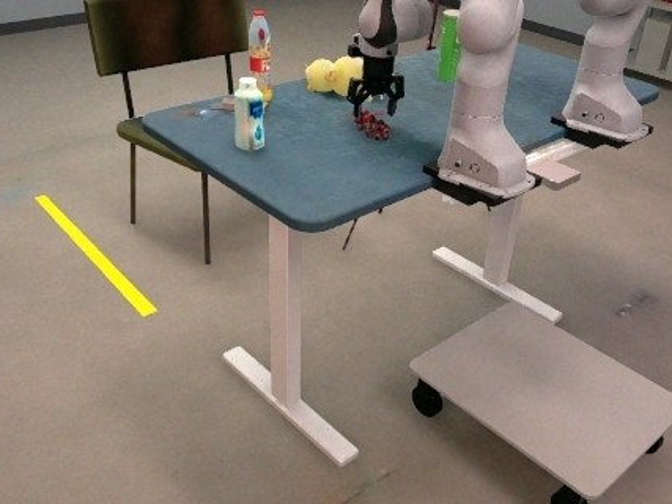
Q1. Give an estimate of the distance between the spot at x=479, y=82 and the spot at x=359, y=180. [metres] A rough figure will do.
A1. 0.3

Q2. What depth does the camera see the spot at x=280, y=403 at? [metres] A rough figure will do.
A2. 2.1

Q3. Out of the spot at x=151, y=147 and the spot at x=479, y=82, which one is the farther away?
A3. spot at x=151, y=147

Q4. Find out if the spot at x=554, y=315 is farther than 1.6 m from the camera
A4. Yes

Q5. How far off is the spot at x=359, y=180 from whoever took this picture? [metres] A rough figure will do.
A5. 1.6

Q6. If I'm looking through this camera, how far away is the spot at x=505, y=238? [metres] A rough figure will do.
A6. 2.6

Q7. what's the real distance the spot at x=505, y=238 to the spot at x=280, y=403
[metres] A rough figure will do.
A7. 1.0

